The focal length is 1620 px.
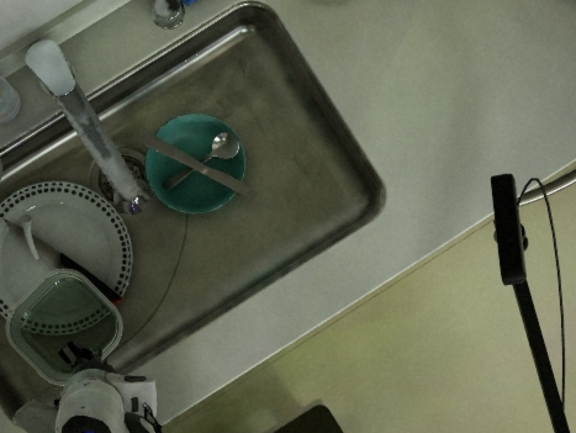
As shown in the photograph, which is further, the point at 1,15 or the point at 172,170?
the point at 172,170

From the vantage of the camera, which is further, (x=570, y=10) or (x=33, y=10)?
(x=570, y=10)

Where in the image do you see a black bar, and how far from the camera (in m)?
(508, 253), 2.272 m

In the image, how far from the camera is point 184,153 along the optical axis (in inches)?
108.51

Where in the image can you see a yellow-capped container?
[6,107]

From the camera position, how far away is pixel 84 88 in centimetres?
267.8

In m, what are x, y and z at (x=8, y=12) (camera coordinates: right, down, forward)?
(-0.396, -0.288, 2.300)

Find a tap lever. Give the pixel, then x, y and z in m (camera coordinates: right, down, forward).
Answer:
[56,69], at (-0.353, -0.223, 2.473)

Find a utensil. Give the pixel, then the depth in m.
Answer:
(222, 142), 2.776 m

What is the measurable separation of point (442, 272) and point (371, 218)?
2.898 feet

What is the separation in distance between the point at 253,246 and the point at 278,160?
15.4 centimetres

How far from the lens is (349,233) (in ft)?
8.89

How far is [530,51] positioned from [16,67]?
0.85 metres

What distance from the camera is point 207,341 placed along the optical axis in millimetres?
2675

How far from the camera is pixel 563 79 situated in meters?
2.73

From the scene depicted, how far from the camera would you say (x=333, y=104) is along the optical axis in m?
2.71

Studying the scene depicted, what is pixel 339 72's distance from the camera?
8.872 ft

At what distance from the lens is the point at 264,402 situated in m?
3.53

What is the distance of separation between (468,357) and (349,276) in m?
0.94

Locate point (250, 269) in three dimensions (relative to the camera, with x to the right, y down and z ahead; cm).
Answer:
(-6.4, 9.2, 282.0)

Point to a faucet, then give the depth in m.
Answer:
(88, 127), 2.557 m

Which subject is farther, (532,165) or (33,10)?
(532,165)
